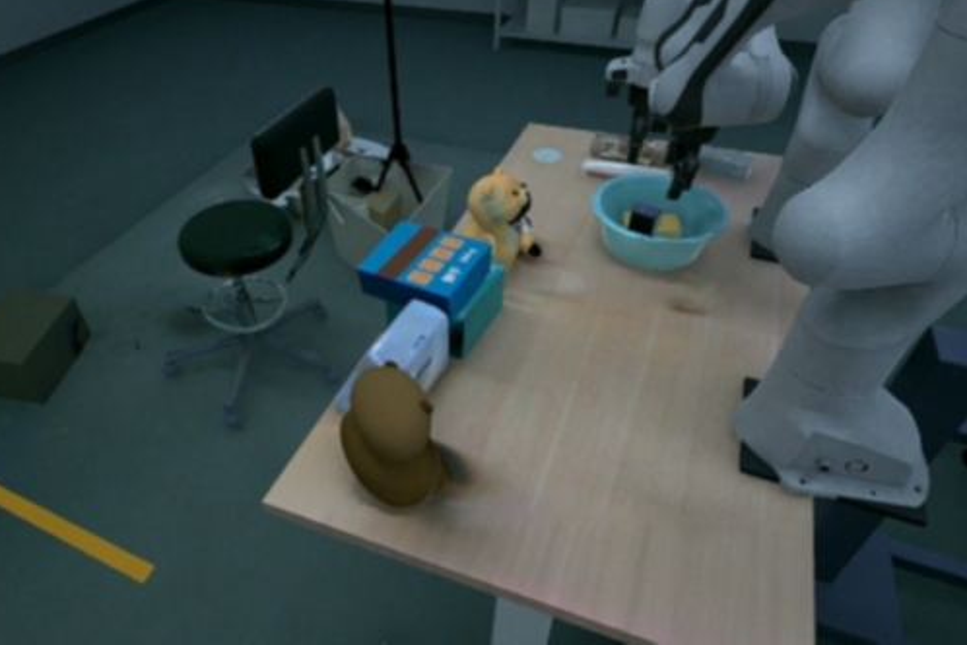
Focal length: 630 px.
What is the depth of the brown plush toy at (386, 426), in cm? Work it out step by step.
Physical size ≈ 17.7 cm
Edge pixels: (364, 371), (417, 502)
Apparent size = √((417 − 364)² + (502 − 371)²) = 141 px
Distance = focal length × physical size ÷ apparent size = 630 × 17.7 ÷ 141 = 79.1 cm
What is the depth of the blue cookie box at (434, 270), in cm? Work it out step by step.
Physical size ≈ 17.2 cm
Edge pixels: (374, 250), (478, 285)
Apparent size = √((478 − 374)² + (285 − 250)²) = 110 px
Distance = focal length × physical size ÷ apparent size = 630 × 17.2 ÷ 110 = 98.5 cm
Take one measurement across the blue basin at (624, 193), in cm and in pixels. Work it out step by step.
Physical size ≈ 21.4 cm
Edge pixels: (602, 221), (727, 221)
Apparent size = 727 − 602 = 125 px
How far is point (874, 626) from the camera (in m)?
1.235
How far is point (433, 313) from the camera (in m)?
0.912
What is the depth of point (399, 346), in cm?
85.8
